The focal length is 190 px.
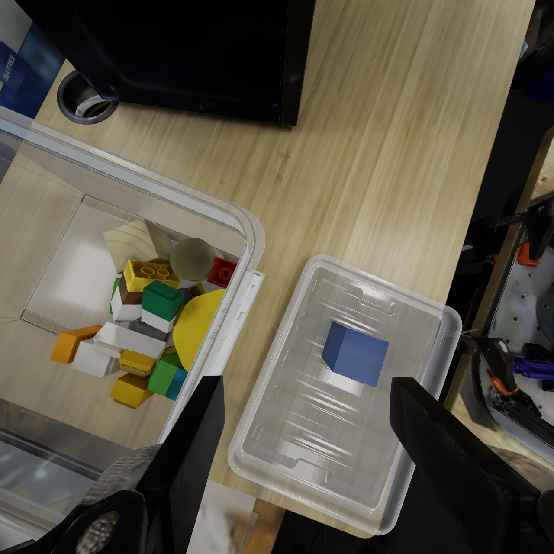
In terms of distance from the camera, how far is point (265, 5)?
168 millimetres

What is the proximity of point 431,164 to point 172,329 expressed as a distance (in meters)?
0.458

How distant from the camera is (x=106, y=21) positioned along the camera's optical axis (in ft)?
0.629

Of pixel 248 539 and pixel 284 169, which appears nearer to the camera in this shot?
pixel 284 169

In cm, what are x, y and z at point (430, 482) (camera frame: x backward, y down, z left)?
(-5.5, 6.0, -4.4)

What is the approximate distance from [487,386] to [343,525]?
301 mm

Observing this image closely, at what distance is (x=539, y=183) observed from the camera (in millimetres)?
343

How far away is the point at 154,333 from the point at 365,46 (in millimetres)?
542

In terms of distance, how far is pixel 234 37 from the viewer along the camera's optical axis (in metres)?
0.191

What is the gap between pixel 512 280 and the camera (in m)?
0.320

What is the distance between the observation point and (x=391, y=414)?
2.92 inches

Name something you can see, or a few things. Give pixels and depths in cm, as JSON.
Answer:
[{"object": "green white brick", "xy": [159, 316], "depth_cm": 19.8}, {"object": "blue block", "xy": [354, 348], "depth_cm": 21.6}, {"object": "beige cylinder", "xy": [186, 263], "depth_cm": 22.1}, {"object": "orange brick", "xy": [67, 353], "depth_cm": 21.6}]

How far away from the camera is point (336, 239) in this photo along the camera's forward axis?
0.934ft

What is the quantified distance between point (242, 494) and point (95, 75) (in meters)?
0.766

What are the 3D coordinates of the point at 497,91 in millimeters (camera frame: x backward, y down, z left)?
(-308, -302, -358)

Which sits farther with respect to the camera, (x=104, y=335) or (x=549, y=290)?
(x=549, y=290)

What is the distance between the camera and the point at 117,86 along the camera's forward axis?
0.856 ft
